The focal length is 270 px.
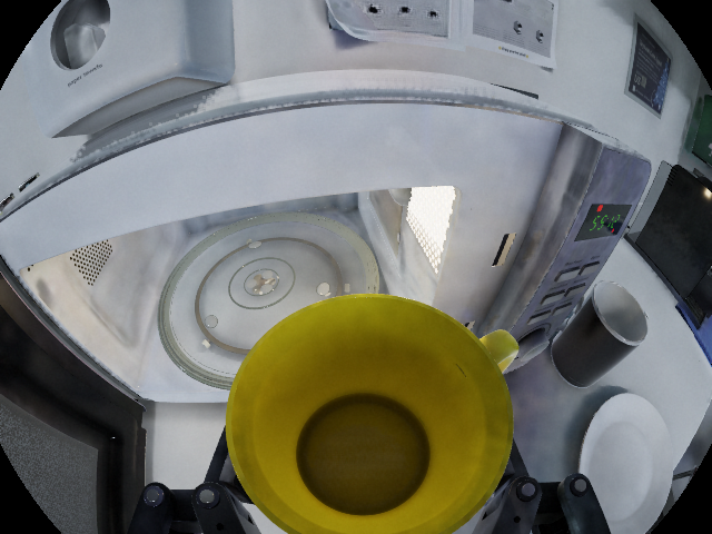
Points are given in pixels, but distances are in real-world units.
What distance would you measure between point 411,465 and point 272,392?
0.306 feet

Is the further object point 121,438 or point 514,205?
point 121,438

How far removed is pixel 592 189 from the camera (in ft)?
0.299

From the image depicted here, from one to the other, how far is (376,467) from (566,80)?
63.0 centimetres

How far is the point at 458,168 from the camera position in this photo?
0.348 ft

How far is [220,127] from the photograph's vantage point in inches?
3.02

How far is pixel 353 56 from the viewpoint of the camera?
0.922ft

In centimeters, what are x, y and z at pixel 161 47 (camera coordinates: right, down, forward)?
(-16.8, -19.1, 13.9)

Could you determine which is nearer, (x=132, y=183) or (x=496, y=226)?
(x=132, y=183)

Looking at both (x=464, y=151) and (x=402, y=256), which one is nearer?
(x=464, y=151)

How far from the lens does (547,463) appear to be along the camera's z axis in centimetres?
17.7

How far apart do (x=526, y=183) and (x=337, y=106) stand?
10.0 centimetres

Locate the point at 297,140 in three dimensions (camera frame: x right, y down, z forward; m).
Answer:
(-0.020, -0.044, 0.087)

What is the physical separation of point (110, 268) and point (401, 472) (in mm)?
312

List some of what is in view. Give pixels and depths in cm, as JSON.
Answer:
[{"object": "mug", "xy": [609, 336], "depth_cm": 17.7}]

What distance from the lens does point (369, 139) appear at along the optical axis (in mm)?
92

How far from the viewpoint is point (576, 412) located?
210mm

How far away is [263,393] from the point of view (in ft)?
0.267
